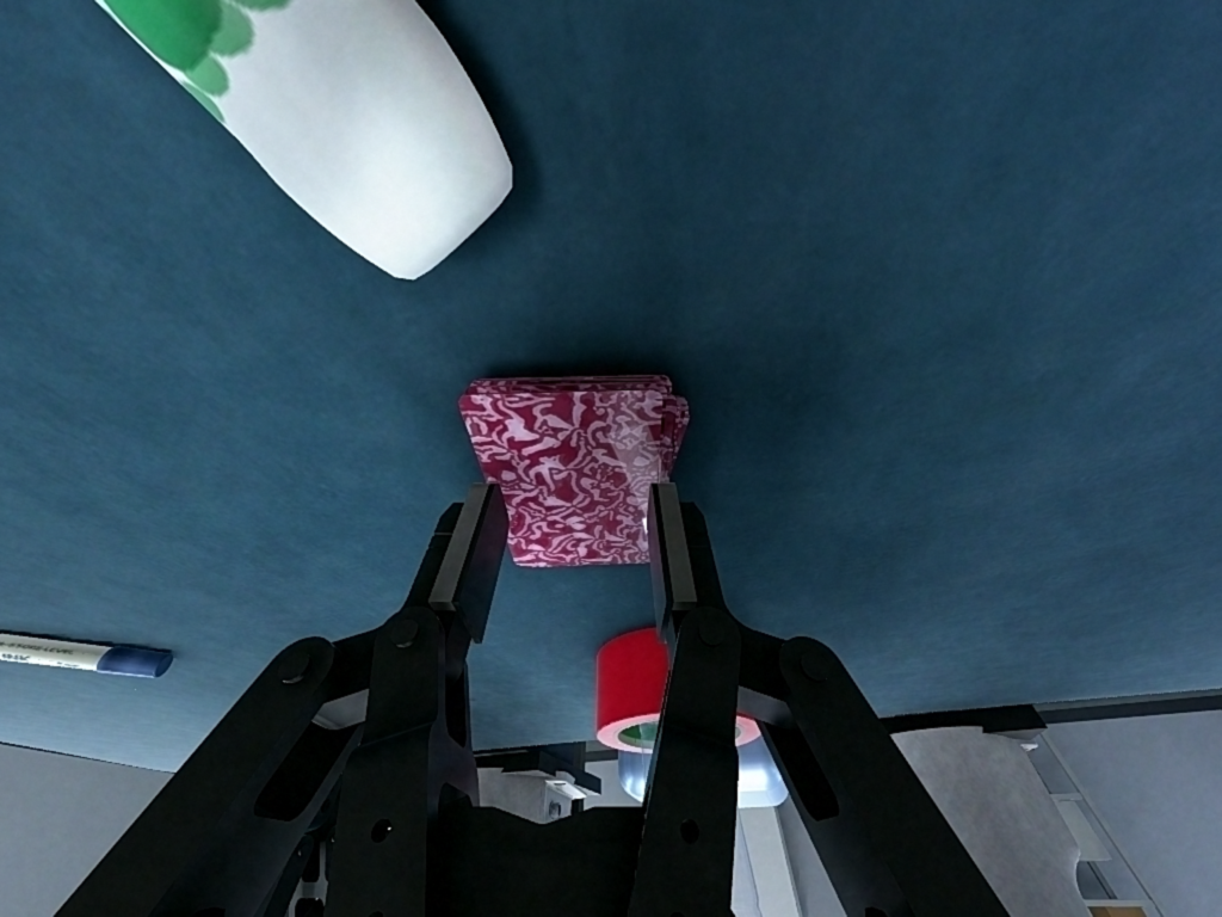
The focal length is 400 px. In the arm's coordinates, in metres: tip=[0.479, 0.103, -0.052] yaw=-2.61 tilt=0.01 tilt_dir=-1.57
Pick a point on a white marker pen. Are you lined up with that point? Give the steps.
White marker pen: pixel (72, 659)
Going straight down, the gripper lands at: (578, 470)
Error right in the image ≈ -0.324 m
Error up in the image ≈ -0.168 m
Image right, in the arm's axes = (cos(yaw), sin(yaw)) = (cos(-2.61), sin(-2.61)) = (-0.862, -0.507)
Image up, in the arm's axes = (-sin(yaw), cos(yaw)) = (0.507, -0.862)
Move = error right · image right + error up · image up = -0.324 · (-0.862, -0.507) + (-0.168) · (0.507, -0.862) = (0.194, 0.309) m
Goal = tip + move = (0.479, 0.103) + (0.194, 0.309) = (0.673, 0.412) m
Length of the move = √(0.194² + 0.309²) = 0.365 m
Lined up (within 0.02 m)? 0.365 ≥ 0.02, so no
